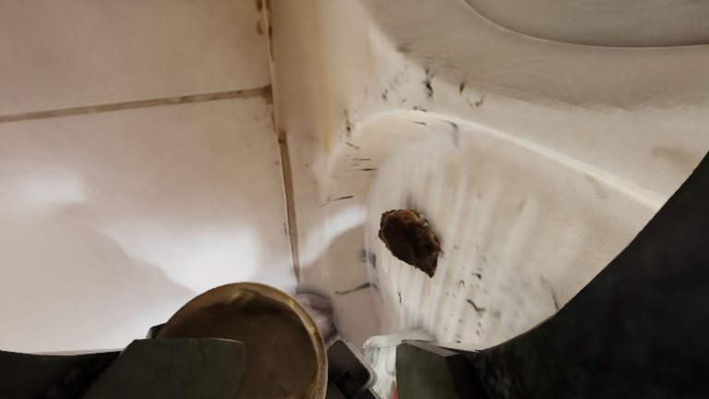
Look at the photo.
How much does the wrist need to advance for the fingertips to be even with the surface at (x=525, y=237)?
0.123 m
Side offset from my fingertips to the surface at (x=525, y=237)?
right by 0.128 m
Robot, how far up or down in your own frame do you need to shift to line up with the surface at (x=672, y=132)?
up by 0.055 m
In which lateral direction, left or right, does the surface at (x=442, y=325) sit relative to the gripper?
right
For alignment with the surface at (x=672, y=132), what lateral step should the arm take?
right by 0.121 m
What forward advance puts the fingertips level with the surface at (x=442, y=325)?
0.197 m
